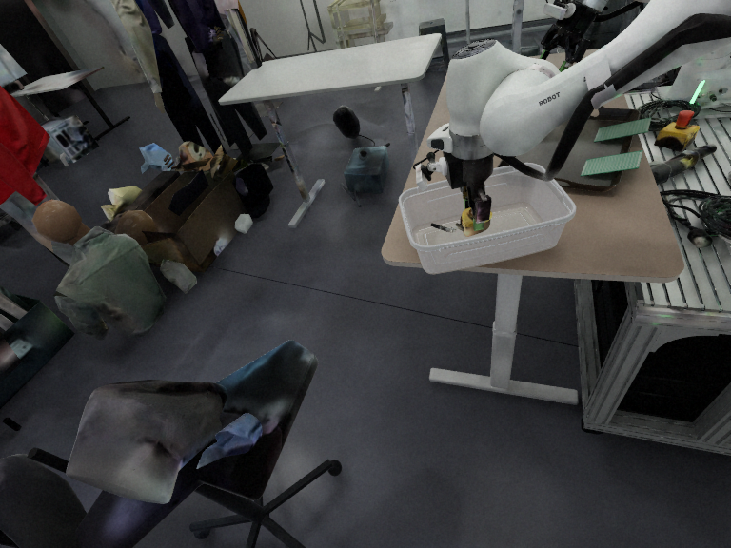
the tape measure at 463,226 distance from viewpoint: 0.83 m.
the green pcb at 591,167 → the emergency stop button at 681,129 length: 0.46 m.
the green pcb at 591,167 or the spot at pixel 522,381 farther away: The spot at pixel 522,381.
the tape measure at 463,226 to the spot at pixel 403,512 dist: 1.04 m.
